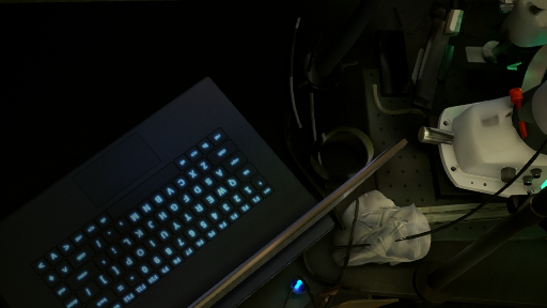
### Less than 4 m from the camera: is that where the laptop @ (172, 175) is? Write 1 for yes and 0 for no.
1

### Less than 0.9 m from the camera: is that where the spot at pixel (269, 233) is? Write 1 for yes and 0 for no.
0

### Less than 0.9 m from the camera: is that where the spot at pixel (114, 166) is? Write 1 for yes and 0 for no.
0

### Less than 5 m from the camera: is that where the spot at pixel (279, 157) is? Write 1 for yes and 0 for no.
1

